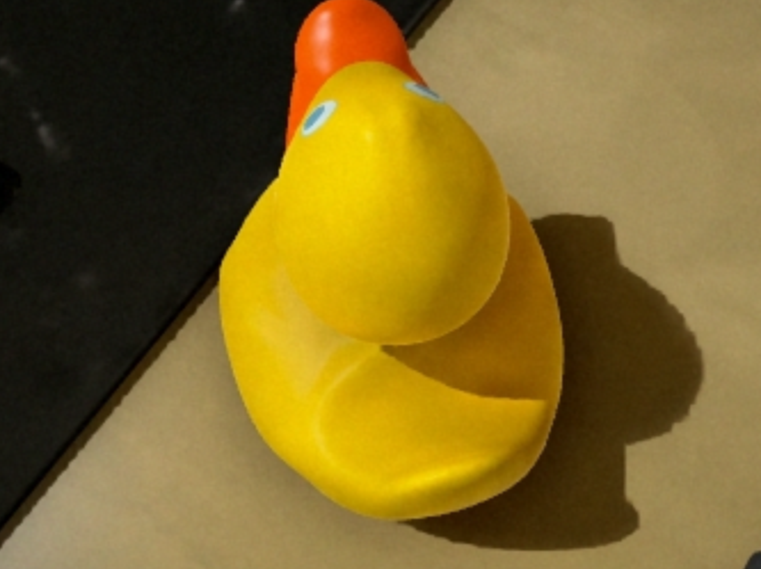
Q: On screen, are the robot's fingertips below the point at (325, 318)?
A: Yes.
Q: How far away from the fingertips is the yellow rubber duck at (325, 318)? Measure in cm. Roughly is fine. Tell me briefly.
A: Close to 3 cm.
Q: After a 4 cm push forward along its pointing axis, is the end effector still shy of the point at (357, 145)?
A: No
